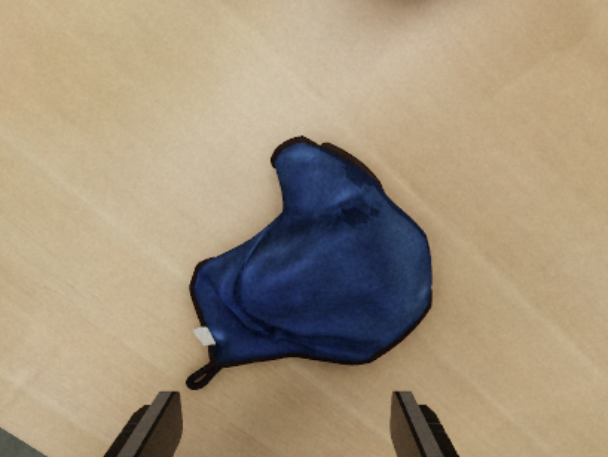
The surface at [95, 316] closer than the blue cloth at [341, 264]? (Y/N)
N.
What distance is the surface at [144, 8] from the camera at? Answer in millimeters.
285 mm.
the depth at the surface at [397, 183]? Answer in millimeters.
306 mm.
